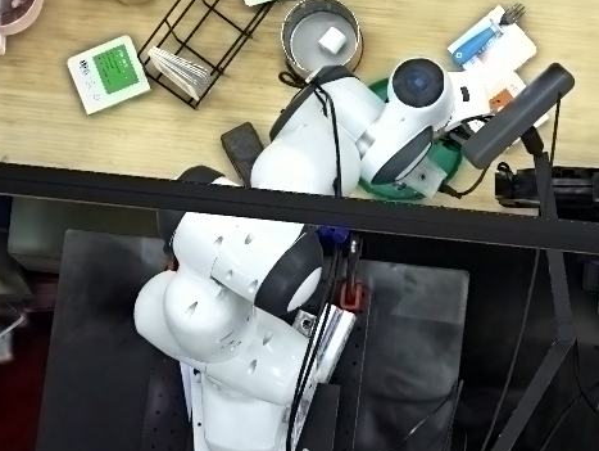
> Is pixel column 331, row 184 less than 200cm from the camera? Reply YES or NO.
NO
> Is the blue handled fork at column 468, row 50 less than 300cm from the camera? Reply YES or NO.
NO
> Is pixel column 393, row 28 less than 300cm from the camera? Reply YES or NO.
NO
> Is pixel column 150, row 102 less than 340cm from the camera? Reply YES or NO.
NO
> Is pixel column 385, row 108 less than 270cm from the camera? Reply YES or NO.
NO
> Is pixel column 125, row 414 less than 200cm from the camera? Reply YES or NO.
NO
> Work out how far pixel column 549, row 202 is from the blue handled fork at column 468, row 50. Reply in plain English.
Estimated: 47cm.
